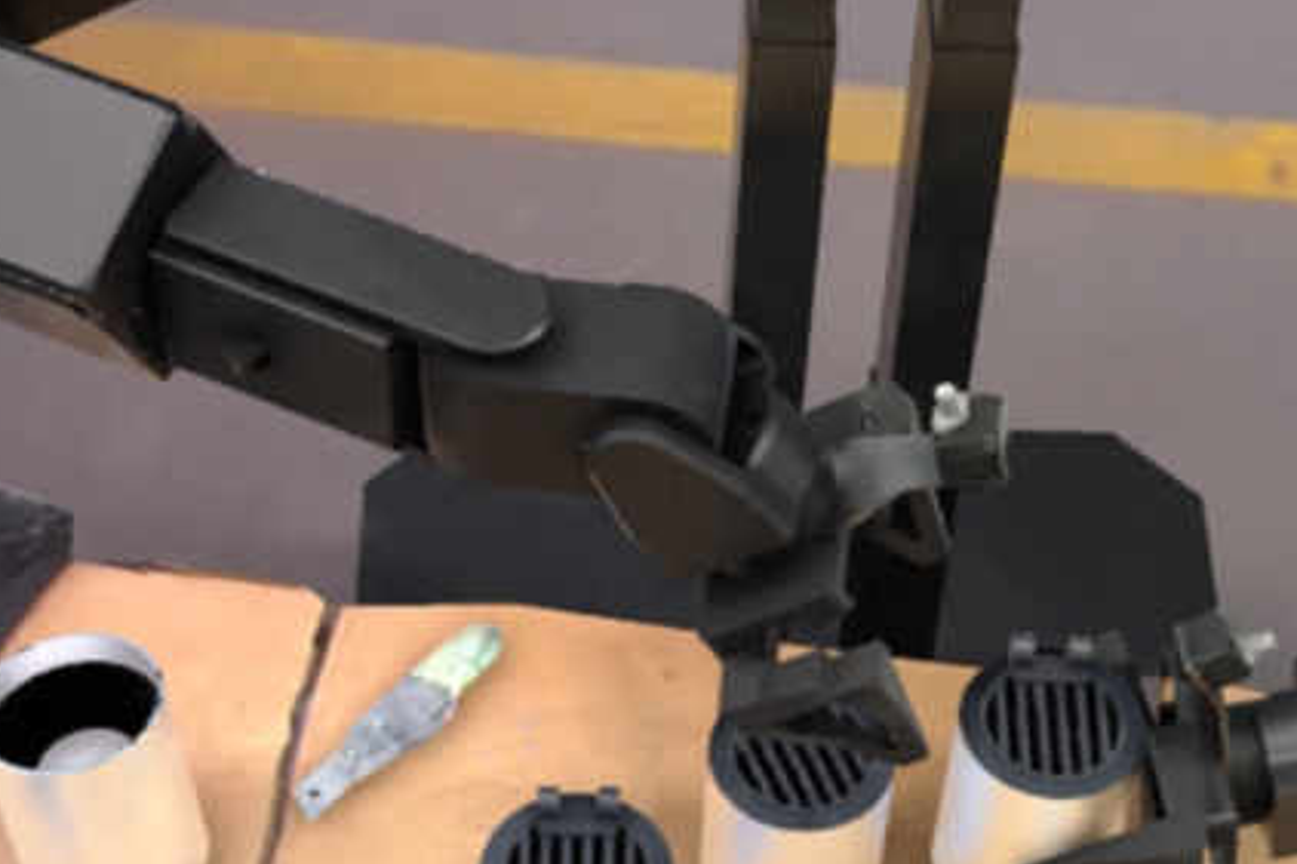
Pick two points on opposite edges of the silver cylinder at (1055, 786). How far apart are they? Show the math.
Real span ≈ 8.1 cm
Edge pixels: (949, 760), (1127, 805)
Span in pixels = √((1127 - 949)² + (805 - 760)²) = 184 px
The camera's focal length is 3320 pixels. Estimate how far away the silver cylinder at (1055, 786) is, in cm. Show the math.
Distance from the camera = focal length · real span / span in pixels = 3320 · 8.1 / 184 = 146.2 cm
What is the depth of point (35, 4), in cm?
131.6
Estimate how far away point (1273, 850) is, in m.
1.510
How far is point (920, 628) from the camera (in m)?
2.068
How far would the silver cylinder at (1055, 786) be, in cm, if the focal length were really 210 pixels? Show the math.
Distance from the camera = focal length · real span / span in pixels = 210 · 8.1 / 184 = 9.2 cm
